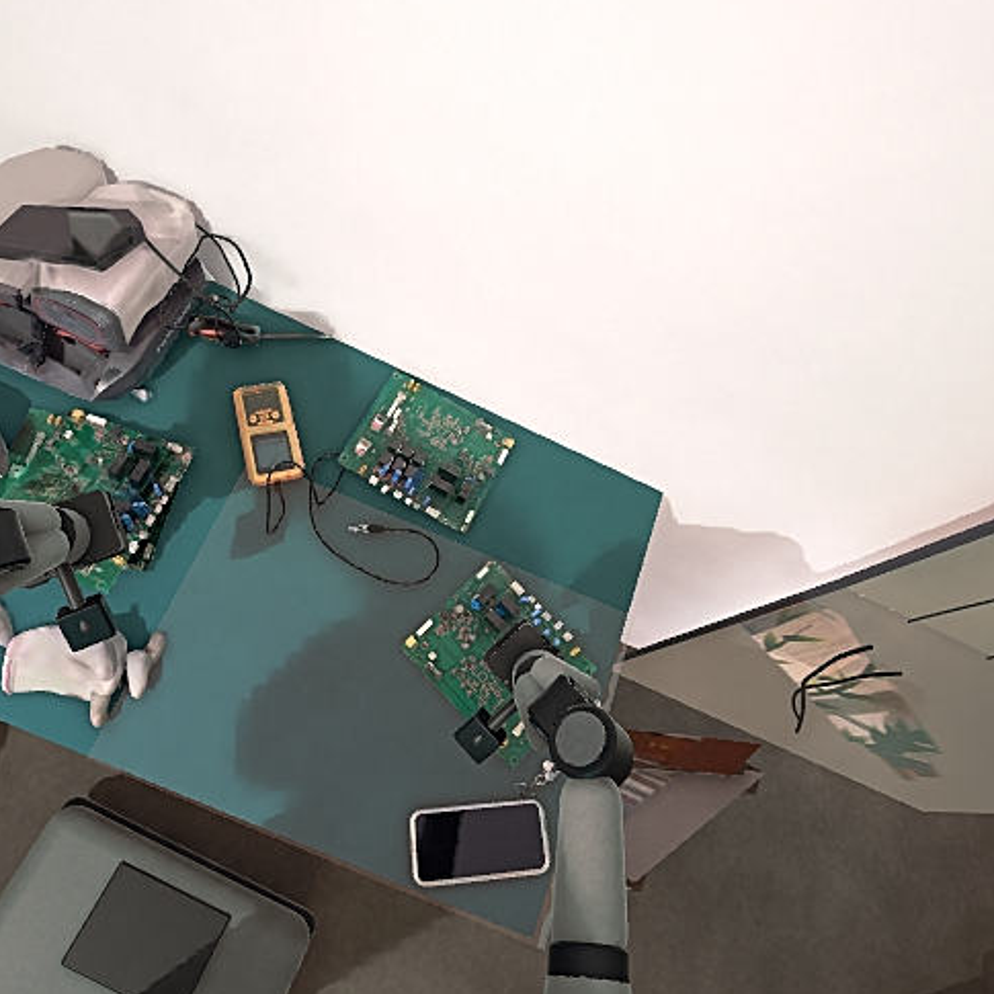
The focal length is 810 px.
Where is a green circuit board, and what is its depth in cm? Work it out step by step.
Pixel: (437, 472)
Endpoints: (365, 417), (489, 487)
Span in the image = √((489 − 365)² + (487 − 417)²) = 142 px
Physical span ≈ 20.4 cm
Depth = focal length × physical span ÷ span in the image = 810 × 20.4 ÷ 142 = 116.4 cm
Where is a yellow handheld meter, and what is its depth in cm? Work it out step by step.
Pixel: (279, 445)
Endpoints: (258, 385), (281, 499)
Span in the image = √((281 − 258)² + (499 − 385)²) = 116 px
Physical span ≈ 16.1 cm
Depth = focal length × physical span ÷ span in the image = 810 × 16.1 ÷ 116 = 112.4 cm
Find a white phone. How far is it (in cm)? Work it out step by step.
Pixel: (499, 841)
Endpoints: (411, 849), (546, 834)
Span in the image = √((546 − 411)² + (849 − 834)²) = 136 px
Physical span ≈ 16.2 cm
Depth = focal length × physical span ÷ span in the image = 810 × 16.2 ÷ 136 = 96.5 cm
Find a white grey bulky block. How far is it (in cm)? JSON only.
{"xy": [140, 273], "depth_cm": 98.1}
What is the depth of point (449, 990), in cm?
150.6
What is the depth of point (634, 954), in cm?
161.5
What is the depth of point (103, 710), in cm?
89.4
